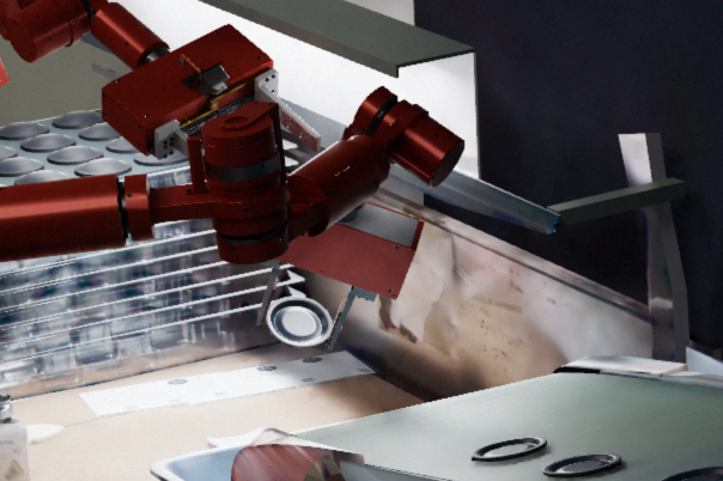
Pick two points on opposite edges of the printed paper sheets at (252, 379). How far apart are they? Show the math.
True size ≈ 33.2 cm
Edges: (88, 406), (363, 362)
Size in pixels = √((363 - 88)² + (406 - 362)²) = 278 px
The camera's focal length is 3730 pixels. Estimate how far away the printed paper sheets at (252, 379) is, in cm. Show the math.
Distance = focal length · true size / size in pixels = 3730 · 33.2 / 278 = 445.5 cm
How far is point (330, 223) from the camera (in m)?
3.346
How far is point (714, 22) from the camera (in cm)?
355.7
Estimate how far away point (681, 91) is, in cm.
363.4
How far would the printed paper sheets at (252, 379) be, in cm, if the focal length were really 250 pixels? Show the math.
Distance = focal length · true size / size in pixels = 250 · 33.2 / 278 = 29.9 cm
